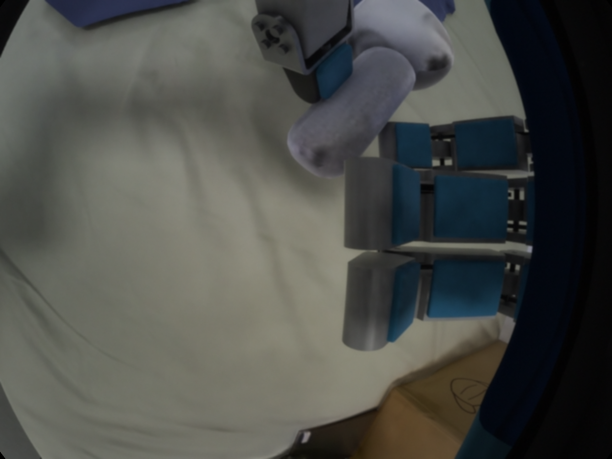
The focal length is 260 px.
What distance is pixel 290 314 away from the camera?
0.266 meters

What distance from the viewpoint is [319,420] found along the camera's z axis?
0.324m

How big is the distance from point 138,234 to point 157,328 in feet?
0.300

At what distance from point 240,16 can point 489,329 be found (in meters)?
0.866

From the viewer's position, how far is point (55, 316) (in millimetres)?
157

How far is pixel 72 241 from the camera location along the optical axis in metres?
0.161

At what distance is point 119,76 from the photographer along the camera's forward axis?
152mm

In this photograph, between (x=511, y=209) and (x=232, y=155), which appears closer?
(x=511, y=209)

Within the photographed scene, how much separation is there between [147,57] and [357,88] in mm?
188

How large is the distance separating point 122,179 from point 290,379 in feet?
0.926

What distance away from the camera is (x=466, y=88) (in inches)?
13.36

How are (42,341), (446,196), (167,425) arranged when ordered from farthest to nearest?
(167,425), (42,341), (446,196)

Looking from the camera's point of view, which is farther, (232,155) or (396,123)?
(232,155)

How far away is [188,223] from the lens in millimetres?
207

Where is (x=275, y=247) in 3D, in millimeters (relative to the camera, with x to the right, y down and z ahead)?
(-29, 17, 245)

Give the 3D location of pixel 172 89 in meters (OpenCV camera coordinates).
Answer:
(-0.112, -0.117, 0.176)

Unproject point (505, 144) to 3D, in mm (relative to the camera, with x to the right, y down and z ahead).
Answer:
(91, -39, 90)

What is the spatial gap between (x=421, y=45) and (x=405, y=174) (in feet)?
0.310

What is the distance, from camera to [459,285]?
0.082m

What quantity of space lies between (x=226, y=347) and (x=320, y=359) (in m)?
0.121

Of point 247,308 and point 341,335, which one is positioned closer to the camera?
point 247,308

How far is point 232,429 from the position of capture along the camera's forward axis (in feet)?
0.855

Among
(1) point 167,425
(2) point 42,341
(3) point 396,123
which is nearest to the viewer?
(3) point 396,123
